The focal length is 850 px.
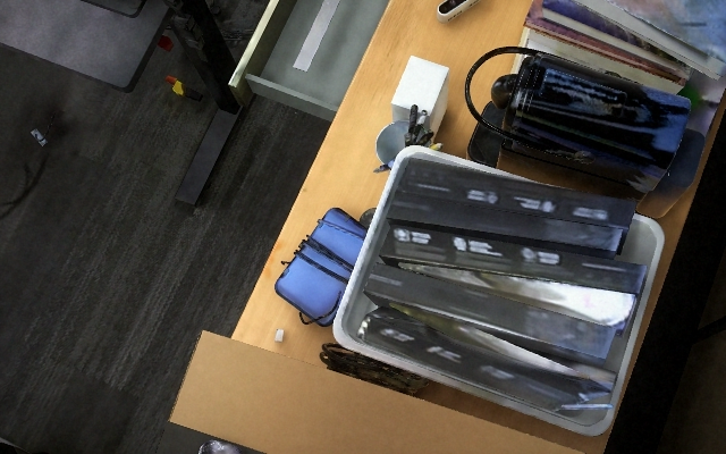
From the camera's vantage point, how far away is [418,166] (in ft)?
3.44

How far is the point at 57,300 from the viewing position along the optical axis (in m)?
2.20

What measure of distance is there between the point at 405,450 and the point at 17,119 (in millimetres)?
1905

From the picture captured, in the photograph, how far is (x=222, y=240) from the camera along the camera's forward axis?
2.21 metres

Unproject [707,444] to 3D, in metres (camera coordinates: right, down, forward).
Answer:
(0.657, 0.414, 1.627)

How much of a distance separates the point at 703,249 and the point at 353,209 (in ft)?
4.10

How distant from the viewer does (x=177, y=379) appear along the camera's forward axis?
2.12 metres

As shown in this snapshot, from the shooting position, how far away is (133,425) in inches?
82.59

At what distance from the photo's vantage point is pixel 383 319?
1.01 m

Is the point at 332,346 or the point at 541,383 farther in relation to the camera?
the point at 332,346

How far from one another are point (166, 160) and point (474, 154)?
4.307 ft

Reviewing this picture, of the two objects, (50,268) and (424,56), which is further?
(50,268)

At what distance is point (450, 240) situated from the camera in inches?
39.78

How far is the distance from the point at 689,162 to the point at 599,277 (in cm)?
20.0

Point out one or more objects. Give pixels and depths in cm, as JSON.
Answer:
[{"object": "metal strip", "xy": [324, 9], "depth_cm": 143.4}, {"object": "book", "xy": [564, 11], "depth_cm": 105.4}, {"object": "slim black carton", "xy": [441, 345], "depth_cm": 97.6}]

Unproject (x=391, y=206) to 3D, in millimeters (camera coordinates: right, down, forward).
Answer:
(35, -26, 1039)

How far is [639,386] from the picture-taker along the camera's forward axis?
202.8 centimetres

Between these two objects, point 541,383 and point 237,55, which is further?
point 237,55
